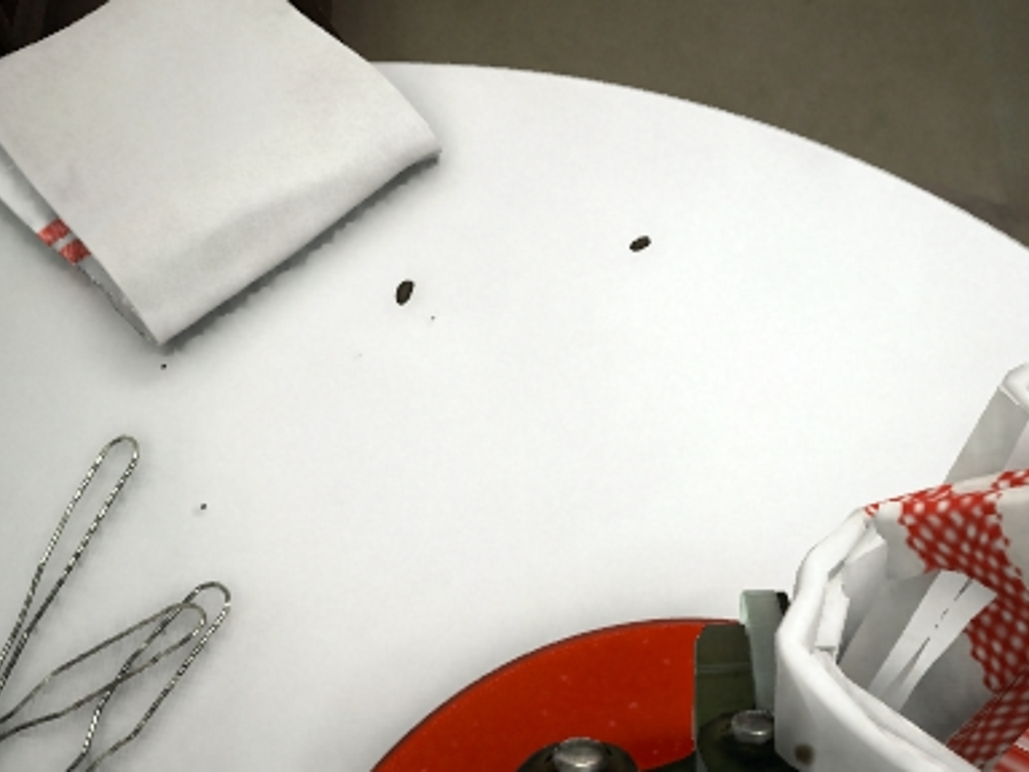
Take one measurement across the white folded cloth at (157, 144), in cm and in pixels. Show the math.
Physical size ≈ 15.0 cm
Edge pixels: (32, 232), (323, 30)
Size in pixels = sqrt((323 - 32)^2 + (232 - 30)^2) = 354 px
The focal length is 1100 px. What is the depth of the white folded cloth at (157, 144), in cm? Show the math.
Distance = focal length * physical size / size in pixels = 1100 * 15.0 / 354 = 46.6 cm
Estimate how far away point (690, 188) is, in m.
0.469
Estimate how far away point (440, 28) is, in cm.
148.1
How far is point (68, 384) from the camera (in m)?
0.448
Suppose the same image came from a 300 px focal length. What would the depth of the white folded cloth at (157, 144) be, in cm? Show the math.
Distance = focal length * physical size / size in pixels = 300 * 15.0 / 354 = 12.7 cm
